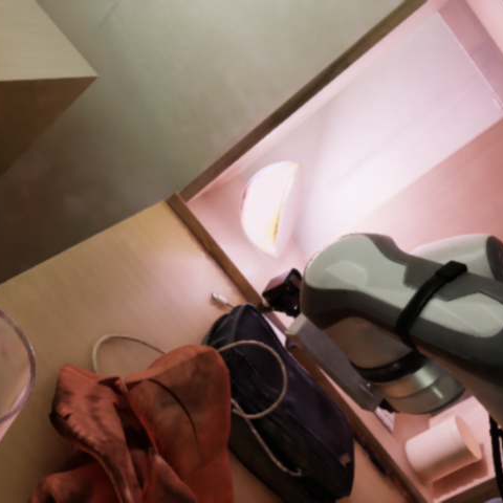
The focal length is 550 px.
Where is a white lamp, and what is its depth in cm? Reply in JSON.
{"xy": [263, 225], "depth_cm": 79.2}
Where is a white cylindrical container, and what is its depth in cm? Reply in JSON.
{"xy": [445, 447], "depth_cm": 82.6}
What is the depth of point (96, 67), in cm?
103.2
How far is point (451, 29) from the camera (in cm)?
83.3
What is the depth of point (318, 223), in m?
1.03
